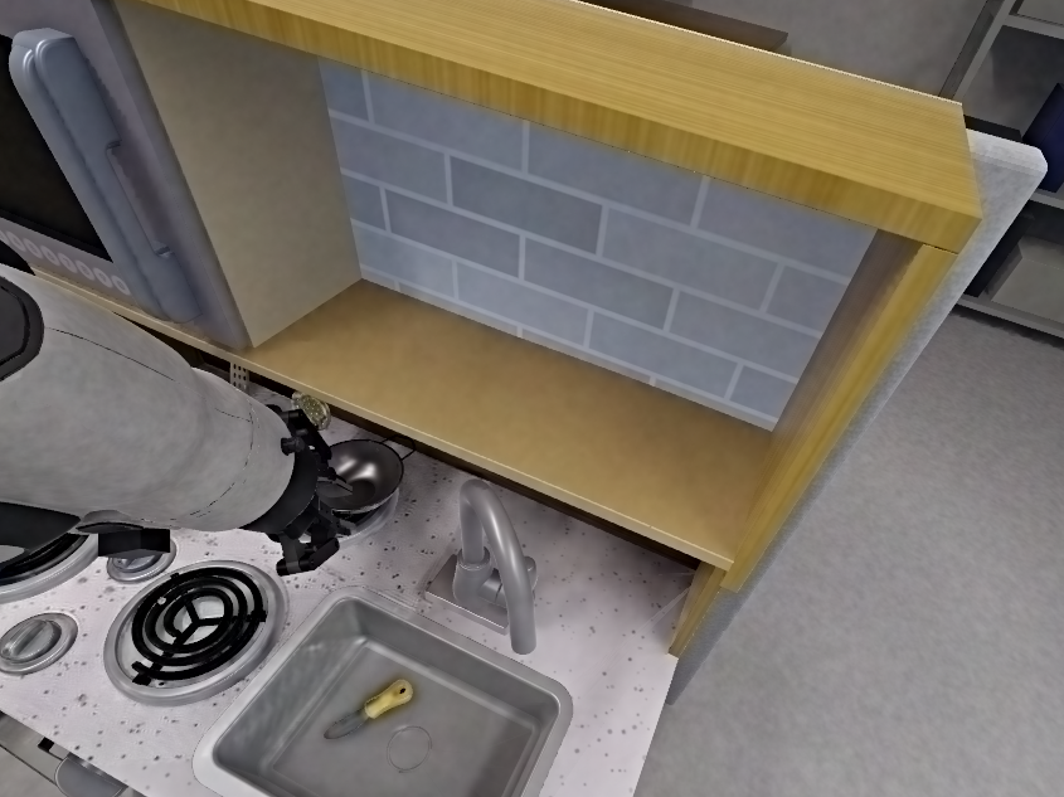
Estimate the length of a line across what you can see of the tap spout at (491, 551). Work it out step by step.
Actual size ≈ 13.0 cm
Endpoints: (464, 483), (532, 652)
Apparent size = √((532 − 464)² + (652 − 483)²) = 182 px
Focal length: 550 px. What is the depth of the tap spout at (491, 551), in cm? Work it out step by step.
Distance from the camera = focal length × actual size ÷ apparent size = 550 × 13.0 ÷ 182 = 39.3 cm
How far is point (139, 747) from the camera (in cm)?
42.8
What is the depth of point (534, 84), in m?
0.194
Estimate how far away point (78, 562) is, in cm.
50.7
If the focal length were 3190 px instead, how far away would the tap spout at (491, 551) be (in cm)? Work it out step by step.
Distance from the camera = focal length × actual size ÷ apparent size = 3190 × 13.0 ÷ 182 = 227.9 cm
